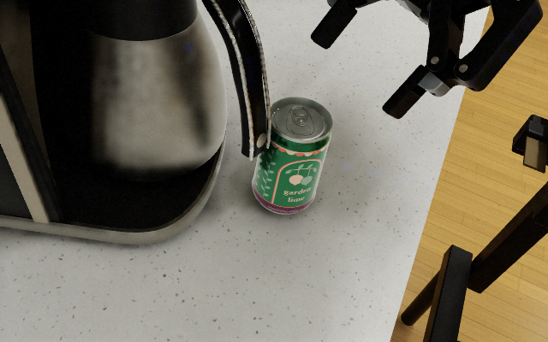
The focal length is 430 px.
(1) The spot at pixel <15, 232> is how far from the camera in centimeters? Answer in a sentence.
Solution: The scene depth at the spot at pixel <15, 232> is 33.5 cm.
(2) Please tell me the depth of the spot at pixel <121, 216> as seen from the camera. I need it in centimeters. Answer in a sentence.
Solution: The spot at pixel <121, 216> lies at roughly 33.5 cm from the camera.
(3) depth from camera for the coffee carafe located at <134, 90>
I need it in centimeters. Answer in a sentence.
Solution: The coffee carafe located at <134, 90> is at a depth of 29.8 cm.
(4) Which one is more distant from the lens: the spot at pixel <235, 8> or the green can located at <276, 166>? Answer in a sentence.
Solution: Ranking the spot at pixel <235, 8> and the green can located at <276, 166> by depth, the farther comes out as the green can located at <276, 166>.
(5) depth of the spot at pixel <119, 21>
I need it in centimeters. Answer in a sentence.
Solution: The spot at pixel <119, 21> sits 27.5 cm from the camera.
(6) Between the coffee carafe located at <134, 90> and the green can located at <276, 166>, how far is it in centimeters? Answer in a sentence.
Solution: As the crow flies, the green can located at <276, 166> to the coffee carafe located at <134, 90> is 11.7 cm.
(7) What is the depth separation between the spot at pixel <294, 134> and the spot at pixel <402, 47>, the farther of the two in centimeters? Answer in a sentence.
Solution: The distance from the camera to the spot at pixel <402, 47> exceeds that to the spot at pixel <294, 134> by 27.4 cm.
